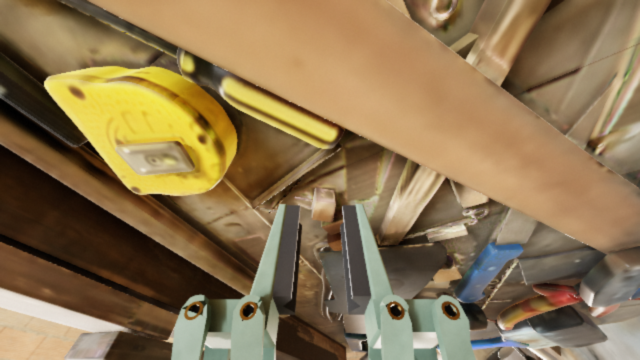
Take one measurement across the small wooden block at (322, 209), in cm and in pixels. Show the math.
Real span ≈ 2.2 cm
Opposite edges: (321, 220), (326, 189)
Apparent span = √((326 − 321)² + (220 − 189)²) = 31 px
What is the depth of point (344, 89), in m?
0.08
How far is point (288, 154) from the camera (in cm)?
12.4
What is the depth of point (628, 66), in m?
0.09
